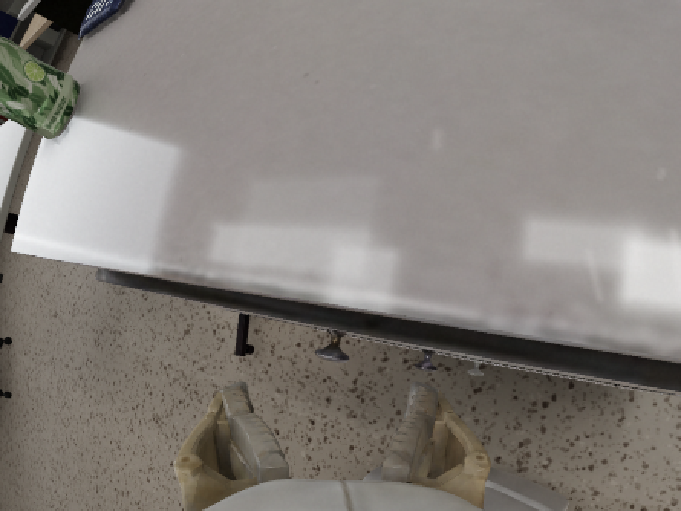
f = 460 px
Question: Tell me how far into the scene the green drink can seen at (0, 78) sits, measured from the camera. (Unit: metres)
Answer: 0.282 metres

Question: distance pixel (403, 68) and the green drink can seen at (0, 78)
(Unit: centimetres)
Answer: 32.8 centimetres

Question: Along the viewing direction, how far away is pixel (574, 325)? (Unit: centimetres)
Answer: 11.5 centimetres

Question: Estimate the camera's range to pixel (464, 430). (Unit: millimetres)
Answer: 147 millimetres

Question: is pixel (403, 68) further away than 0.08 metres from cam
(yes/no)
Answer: yes

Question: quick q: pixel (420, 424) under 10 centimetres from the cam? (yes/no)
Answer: no

